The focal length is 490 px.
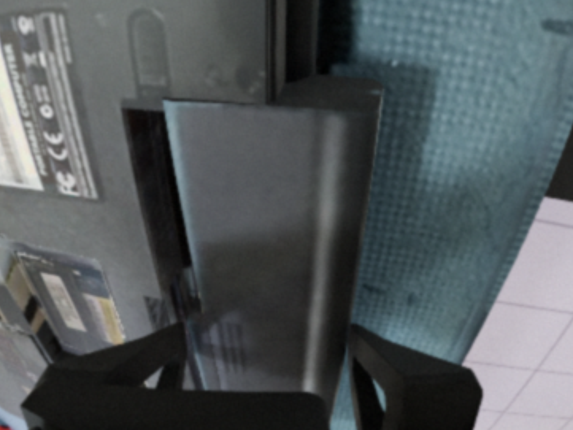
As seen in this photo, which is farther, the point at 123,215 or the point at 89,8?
the point at 123,215

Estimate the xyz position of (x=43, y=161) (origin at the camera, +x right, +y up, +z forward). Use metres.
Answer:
(-0.075, 0.017, 0.138)

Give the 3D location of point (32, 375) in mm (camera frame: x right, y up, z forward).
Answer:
(-154, -95, 257)

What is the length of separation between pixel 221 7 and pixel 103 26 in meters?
0.030

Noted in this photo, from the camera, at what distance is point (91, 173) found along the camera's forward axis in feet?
0.449

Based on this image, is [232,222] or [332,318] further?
[332,318]

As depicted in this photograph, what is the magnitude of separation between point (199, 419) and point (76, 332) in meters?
0.159

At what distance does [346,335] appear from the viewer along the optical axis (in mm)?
168

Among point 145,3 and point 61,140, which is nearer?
point 145,3

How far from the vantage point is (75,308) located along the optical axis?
8.39 inches

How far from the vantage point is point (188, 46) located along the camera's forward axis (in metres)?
0.105

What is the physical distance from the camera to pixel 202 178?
0.419ft

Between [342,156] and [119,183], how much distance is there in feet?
0.213

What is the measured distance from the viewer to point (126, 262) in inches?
6.30

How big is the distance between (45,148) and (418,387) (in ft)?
0.402

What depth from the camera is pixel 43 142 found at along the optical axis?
133mm

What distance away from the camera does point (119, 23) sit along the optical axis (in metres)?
0.104
